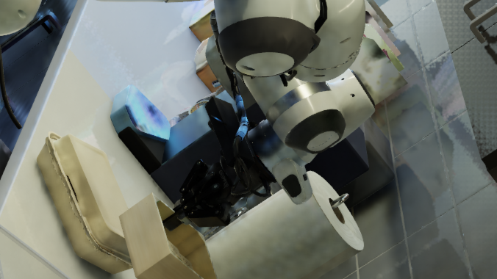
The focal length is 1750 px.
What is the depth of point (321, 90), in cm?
240.5
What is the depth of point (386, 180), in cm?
328.9
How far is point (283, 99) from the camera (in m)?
2.403
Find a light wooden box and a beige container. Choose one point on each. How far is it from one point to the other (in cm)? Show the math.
Light wooden box: pixel (164, 266), depth: about 247.0 cm
Beige container: pixel (76, 204), depth: about 262.3 cm
Gap across the image: about 14.3 cm
Depth gap = 262.3 - 247.0 = 15.3 cm
Distance = sqrt(gap across the image^2 + depth gap^2) = sqrt(14.3^2 + 15.3^2) = 20.9 cm
